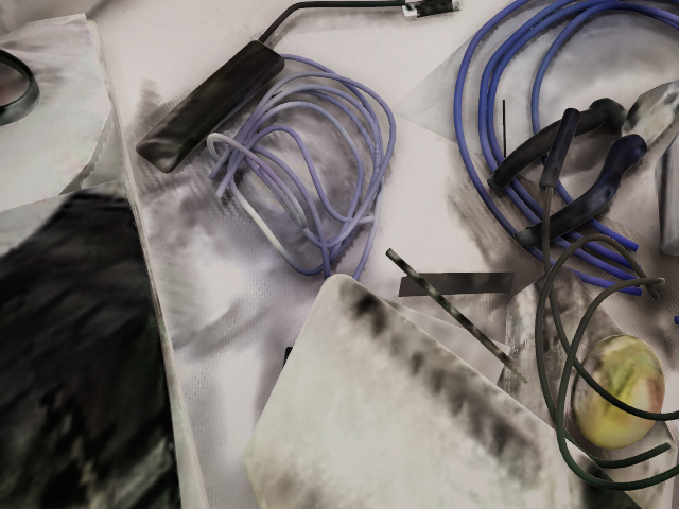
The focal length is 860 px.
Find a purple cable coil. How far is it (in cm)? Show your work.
Location: (246, 142)
Endpoints: (263, 231), (378, 95)
Size in pixels = √((378 - 263)² + (231 - 95)²) = 178 px
True size ≈ 10.9 cm
Depth = focal length · true size / size in pixels = 860 · 10.9 / 178 = 52.7 cm
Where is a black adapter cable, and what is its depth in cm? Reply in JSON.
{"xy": [203, 102], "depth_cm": 50.4}
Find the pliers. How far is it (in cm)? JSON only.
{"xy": [657, 115], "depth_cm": 54.8}
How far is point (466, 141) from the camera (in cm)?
53.4
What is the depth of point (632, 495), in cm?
45.3
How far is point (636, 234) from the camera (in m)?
0.525
